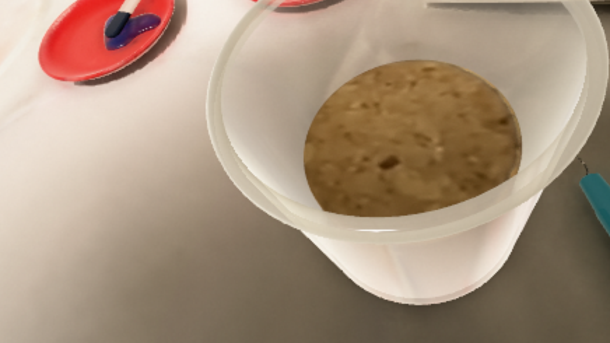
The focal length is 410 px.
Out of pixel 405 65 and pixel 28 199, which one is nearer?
pixel 405 65

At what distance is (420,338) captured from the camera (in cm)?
8.9

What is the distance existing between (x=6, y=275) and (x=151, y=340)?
58mm

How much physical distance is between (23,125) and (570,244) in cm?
19.0

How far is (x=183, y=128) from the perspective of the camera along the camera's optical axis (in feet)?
0.474

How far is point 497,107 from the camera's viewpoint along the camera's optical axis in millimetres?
75

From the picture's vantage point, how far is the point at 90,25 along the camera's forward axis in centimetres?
19.1

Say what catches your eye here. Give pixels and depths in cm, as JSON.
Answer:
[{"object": "red dish", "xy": [63, 53], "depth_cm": 18.4}, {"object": "clear plastic cup", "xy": [326, 39], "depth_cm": 8.5}]

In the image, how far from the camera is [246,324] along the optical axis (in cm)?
10.3

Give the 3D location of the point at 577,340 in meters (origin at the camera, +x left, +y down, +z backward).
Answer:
(-0.056, 0.035, -0.079)

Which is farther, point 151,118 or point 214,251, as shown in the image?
point 151,118

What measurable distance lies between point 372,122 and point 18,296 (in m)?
0.116

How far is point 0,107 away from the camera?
0.182 m

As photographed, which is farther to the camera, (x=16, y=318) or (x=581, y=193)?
(x=16, y=318)

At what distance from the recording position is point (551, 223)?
0.299 feet

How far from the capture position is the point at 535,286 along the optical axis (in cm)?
8.6

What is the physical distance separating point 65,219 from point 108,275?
2.9 centimetres

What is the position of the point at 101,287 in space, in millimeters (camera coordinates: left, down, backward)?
(56, 32, -122)
